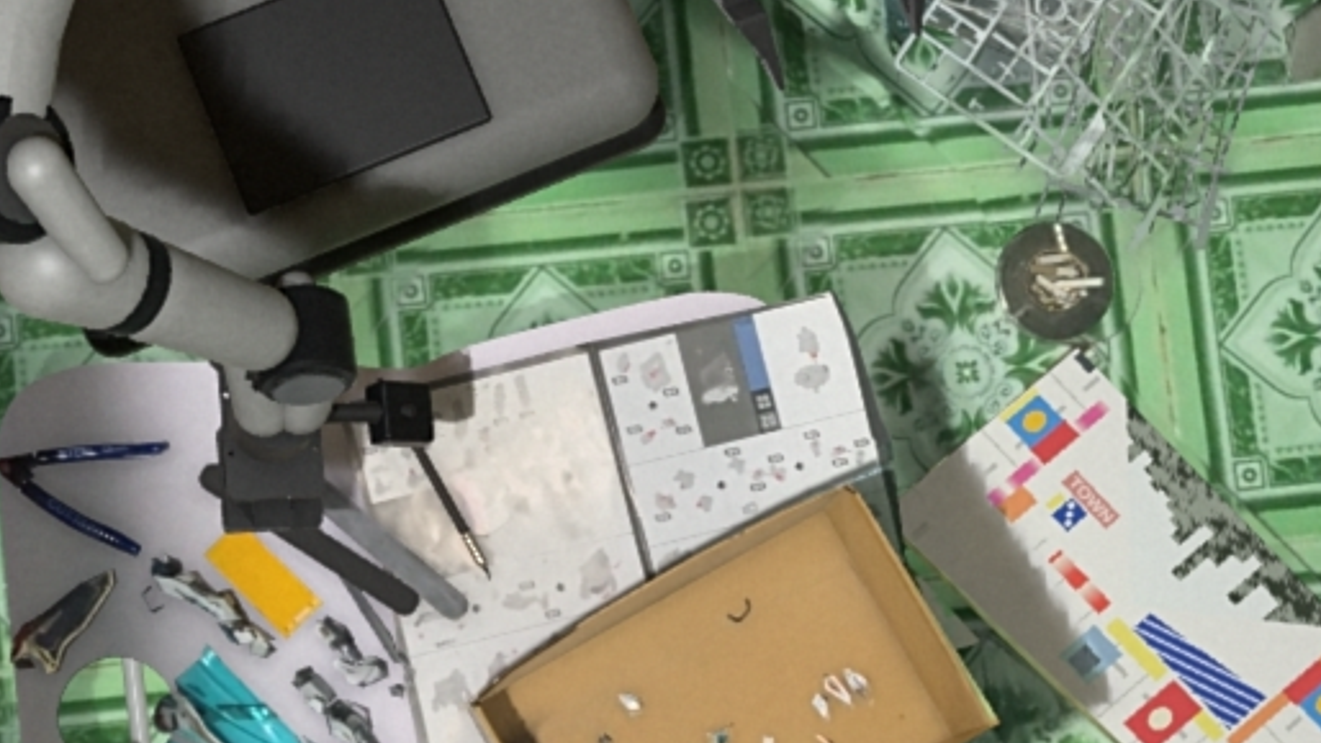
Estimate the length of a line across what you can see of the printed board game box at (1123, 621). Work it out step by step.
Physical span ≈ 19.9 cm
Opposite edges: (1057, 688), (1234, 511)
Span in pixels = sqrt((1234 - 1057)^2 + (688 - 511)^2) = 250 px
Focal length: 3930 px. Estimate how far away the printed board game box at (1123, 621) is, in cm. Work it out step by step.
Depth = focal length * physical span / span in pixels = 3930 * 19.9 / 250 = 312.8 cm
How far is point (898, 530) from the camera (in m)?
2.83
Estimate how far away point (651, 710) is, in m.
2.79
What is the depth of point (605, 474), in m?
2.82
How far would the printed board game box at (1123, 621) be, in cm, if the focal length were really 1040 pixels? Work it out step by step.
Depth = focal length * physical span / span in pixels = 1040 * 19.9 / 250 = 82.8 cm
